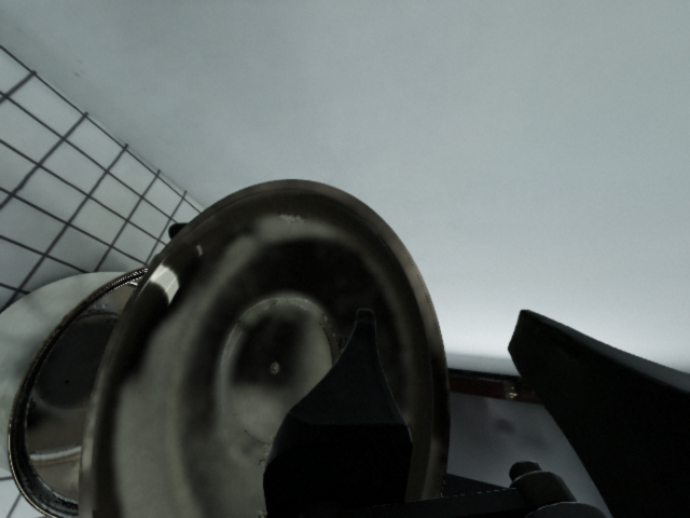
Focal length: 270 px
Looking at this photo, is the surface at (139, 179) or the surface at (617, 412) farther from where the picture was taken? The surface at (139, 179)
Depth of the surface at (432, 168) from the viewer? About 325 millimetres
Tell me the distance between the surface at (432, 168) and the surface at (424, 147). About 35 millimetres
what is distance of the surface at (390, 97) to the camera About 252 millimetres
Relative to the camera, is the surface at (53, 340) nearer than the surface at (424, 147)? Yes
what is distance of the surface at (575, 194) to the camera About 332 millimetres
